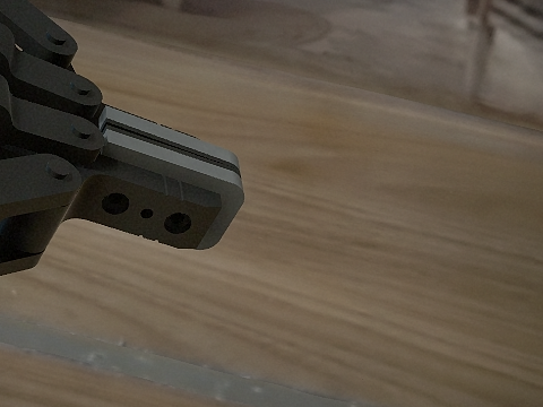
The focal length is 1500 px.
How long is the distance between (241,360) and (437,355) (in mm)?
98

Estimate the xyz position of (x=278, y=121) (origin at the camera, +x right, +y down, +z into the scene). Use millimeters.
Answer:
(4, -48, 873)

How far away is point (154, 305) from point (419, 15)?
0.262 metres

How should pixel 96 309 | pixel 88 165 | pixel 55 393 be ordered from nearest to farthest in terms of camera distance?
pixel 88 165
pixel 55 393
pixel 96 309

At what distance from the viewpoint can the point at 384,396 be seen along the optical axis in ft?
2.356

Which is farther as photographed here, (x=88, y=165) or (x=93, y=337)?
(x=93, y=337)

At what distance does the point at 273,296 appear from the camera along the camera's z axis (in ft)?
2.500

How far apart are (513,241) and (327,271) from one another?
10.8 centimetres

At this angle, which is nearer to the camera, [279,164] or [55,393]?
[55,393]

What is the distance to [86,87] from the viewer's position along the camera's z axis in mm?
351

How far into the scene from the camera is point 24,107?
0.334 m

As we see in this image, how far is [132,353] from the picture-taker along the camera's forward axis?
2.371ft

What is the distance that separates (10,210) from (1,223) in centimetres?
2.0

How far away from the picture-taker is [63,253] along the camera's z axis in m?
0.771

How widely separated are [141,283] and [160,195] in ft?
1.374

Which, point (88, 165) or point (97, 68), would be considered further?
point (97, 68)

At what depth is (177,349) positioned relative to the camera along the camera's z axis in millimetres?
727

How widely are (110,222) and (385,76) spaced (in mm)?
592

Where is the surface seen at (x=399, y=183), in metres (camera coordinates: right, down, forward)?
(0.072, -0.011, 0.841)

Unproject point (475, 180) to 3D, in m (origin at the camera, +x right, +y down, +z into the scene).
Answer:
(0.116, -0.013, 0.850)

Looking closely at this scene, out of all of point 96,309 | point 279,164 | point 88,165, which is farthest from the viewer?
point 279,164

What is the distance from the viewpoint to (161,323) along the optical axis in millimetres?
740

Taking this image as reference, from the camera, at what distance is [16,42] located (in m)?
0.361
